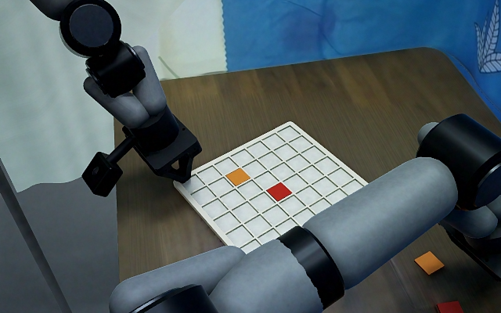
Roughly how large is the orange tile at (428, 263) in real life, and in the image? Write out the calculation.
Physical size ≈ 2.6 cm
Endpoints: (421, 255), (436, 271)
Apparent size = √((436 - 421)² + (271 - 255)²) = 22 px
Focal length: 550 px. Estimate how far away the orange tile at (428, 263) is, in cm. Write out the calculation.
Distance = focal length · physical size / apparent size = 550 · 2.6 / 22 = 65.0 cm
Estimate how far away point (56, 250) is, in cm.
164.3
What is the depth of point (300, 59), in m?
1.01
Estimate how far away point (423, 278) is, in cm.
66.7
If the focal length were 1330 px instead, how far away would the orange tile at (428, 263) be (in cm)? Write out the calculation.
Distance = focal length · physical size / apparent size = 1330 · 2.6 / 22 = 157.2 cm
